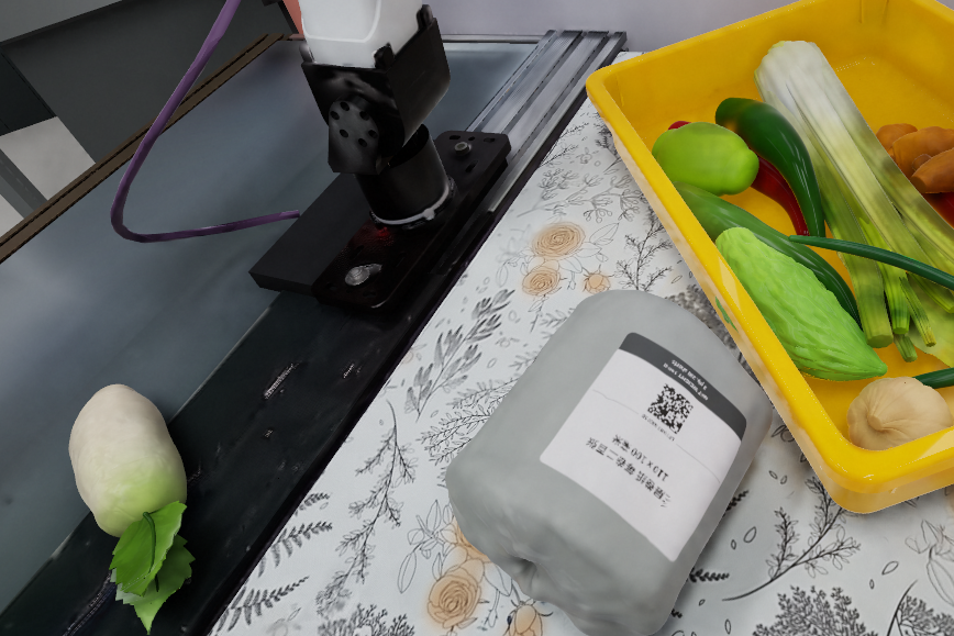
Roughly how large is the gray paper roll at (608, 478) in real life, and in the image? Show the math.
True size ≈ 13.5 cm
Opposite edges: (520, 589), (720, 339)
Apparent size = √((720 − 520)² + (589 − 339)²) = 320 px
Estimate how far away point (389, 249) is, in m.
0.524
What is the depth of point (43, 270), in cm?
65.7
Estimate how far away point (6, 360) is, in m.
0.575
